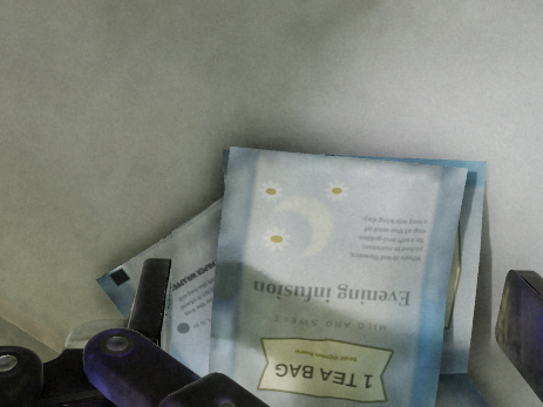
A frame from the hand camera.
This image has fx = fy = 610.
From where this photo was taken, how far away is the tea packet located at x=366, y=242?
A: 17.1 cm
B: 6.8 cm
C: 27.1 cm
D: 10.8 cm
A

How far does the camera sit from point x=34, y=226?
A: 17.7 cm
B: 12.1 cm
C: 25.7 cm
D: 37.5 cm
A

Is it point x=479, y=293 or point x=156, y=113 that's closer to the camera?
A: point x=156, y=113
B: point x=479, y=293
A

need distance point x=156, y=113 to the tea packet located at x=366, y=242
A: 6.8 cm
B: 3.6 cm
A

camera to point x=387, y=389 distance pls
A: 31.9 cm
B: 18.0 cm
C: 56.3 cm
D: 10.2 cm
B

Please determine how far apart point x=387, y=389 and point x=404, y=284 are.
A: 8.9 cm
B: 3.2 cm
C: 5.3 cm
B

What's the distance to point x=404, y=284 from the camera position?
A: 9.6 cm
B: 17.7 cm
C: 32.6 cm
B

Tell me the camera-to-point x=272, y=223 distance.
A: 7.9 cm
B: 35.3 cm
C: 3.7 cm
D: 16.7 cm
D

